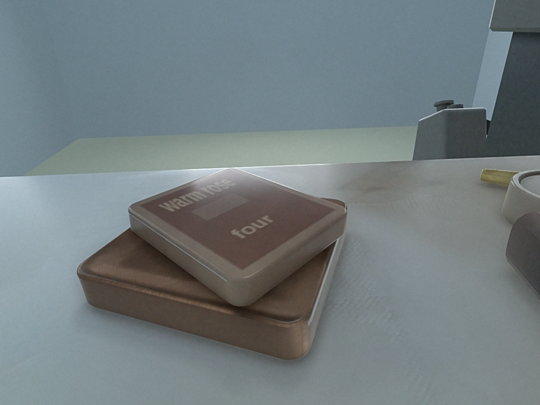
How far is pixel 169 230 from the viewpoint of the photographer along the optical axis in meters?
0.123

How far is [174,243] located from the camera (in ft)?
0.384

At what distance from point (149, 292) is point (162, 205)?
4.1 cm

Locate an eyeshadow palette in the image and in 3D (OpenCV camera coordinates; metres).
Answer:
(215, 241), at (-0.017, 0.013, 0.115)

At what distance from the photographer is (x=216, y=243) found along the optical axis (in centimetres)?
11.4

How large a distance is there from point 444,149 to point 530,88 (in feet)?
0.785

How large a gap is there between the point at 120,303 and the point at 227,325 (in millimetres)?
39

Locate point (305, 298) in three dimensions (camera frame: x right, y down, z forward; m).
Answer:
(0.010, 0.028, 0.106)

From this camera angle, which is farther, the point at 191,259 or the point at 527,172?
the point at 527,172

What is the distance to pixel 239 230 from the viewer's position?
12.2 centimetres

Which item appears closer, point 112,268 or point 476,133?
point 112,268

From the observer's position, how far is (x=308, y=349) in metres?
0.104

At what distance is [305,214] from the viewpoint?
0.429ft

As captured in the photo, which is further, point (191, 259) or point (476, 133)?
point (476, 133)

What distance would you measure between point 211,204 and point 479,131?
2.312ft

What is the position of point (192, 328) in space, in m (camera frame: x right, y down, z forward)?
(-0.024, 0.038, 0.110)

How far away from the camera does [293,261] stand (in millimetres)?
113

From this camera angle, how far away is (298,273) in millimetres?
116
